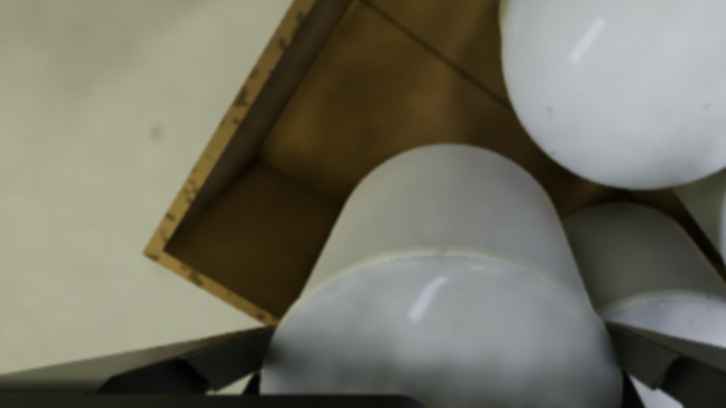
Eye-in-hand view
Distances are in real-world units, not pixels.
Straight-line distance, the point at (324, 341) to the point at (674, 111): 113 millimeters.
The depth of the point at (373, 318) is 129 millimeters.
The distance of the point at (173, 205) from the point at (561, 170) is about 165 millimeters.
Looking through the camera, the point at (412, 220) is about 142 millimeters away.
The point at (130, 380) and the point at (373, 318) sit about 48 millimeters from each other.
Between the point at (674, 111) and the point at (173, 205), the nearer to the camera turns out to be the point at (674, 111).
